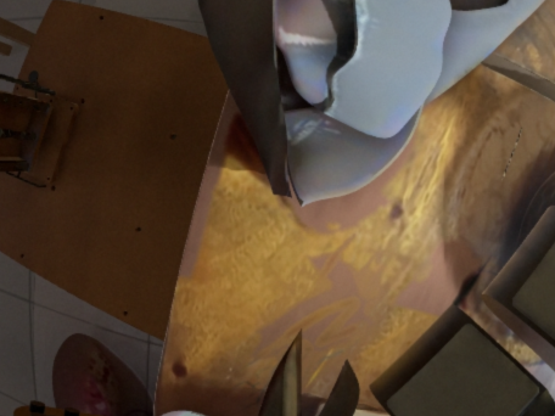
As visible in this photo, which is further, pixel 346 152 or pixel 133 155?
pixel 133 155

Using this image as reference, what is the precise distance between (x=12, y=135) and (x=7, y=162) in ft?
0.17

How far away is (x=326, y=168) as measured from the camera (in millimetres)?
149

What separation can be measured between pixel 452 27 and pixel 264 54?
3.59 inches

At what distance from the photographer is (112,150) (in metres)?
0.68

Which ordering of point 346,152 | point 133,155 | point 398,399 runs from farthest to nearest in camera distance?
1. point 133,155
2. point 346,152
3. point 398,399

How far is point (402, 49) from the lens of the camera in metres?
0.14

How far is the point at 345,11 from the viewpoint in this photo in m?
0.14

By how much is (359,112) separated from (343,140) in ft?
0.06

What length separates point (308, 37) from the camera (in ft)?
0.45

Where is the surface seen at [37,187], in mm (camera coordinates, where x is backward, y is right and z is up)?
(-693, -513, 55)

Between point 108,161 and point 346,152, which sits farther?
point 108,161

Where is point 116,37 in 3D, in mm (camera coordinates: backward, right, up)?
(-658, -324, 347)

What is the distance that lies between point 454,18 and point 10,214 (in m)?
0.89

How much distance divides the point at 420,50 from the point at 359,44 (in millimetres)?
31

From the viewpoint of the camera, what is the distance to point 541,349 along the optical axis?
0.216ft

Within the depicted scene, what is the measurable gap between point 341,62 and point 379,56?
1.5cm

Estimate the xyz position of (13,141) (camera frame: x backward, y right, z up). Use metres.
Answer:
(-0.604, -0.512, 0.141)

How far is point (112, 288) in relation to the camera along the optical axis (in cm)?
70.0

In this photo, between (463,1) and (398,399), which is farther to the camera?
(463,1)

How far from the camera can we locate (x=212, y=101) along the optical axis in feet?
2.16

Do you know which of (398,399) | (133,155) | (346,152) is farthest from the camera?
(133,155)

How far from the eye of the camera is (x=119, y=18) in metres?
0.66
